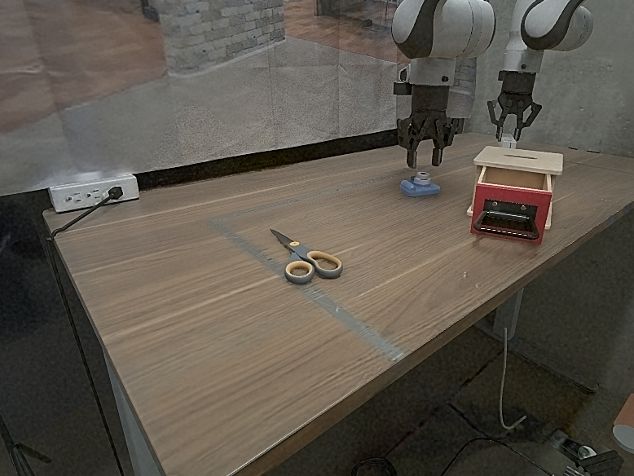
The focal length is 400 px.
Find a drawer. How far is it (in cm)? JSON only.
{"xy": [499, 207], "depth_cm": 65.9}
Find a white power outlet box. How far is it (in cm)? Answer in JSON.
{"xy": [68, 203], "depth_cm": 74.0}
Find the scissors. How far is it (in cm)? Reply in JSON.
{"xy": [305, 262], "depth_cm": 56.6}
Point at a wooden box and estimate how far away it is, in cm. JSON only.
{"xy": [521, 163], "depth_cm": 72.2}
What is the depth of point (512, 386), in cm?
153.2
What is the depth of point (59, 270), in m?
0.842
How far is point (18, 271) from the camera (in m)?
0.779
